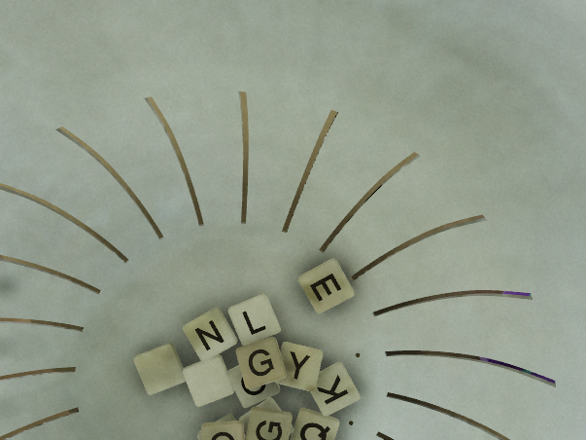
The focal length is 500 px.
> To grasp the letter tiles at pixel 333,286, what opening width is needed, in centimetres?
Around 1.9cm
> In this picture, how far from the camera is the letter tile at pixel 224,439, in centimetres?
Around 22.3cm
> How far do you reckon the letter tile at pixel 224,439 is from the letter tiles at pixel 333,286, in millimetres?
Around 83mm
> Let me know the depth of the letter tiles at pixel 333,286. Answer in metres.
Around 0.218m
